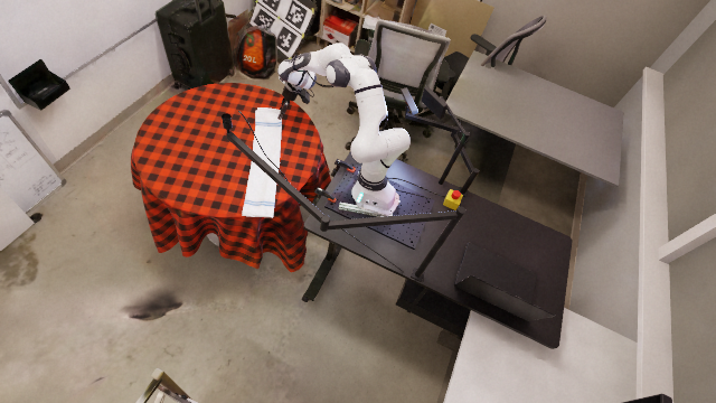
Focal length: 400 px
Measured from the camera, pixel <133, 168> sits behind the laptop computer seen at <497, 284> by 0.30 metres.
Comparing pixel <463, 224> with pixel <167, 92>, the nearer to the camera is pixel <463, 224>.
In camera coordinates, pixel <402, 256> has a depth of 1.79 metres.
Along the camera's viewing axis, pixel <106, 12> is 2.43 metres out.
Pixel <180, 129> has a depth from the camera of 2.07 metres.
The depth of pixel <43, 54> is 2.19 metres.
